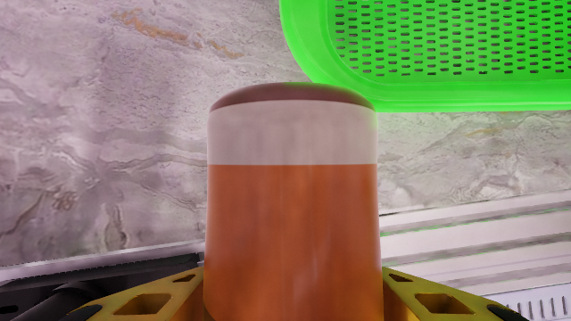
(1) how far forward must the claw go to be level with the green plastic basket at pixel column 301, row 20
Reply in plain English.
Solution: The green plastic basket lies ahead of the gripper tips, along the gripper axis, by 67 mm.
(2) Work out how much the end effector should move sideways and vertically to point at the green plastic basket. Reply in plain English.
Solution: You point straight at the green plastic basket after moving 5 mm right and 101 mm up.
